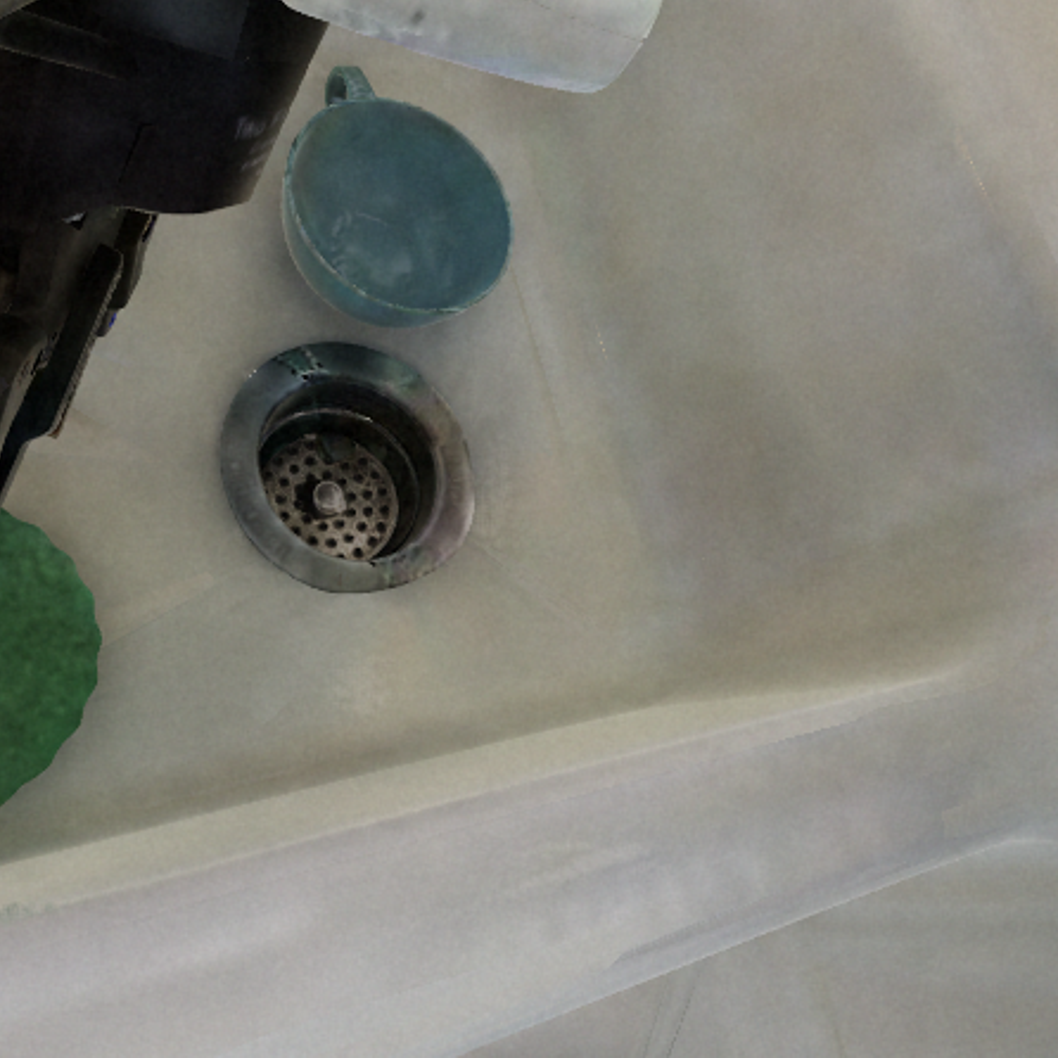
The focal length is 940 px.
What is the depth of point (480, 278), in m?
0.413
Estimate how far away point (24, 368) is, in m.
0.156
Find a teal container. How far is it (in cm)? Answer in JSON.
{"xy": [361, 224], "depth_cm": 43.2}
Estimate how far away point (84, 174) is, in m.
0.164
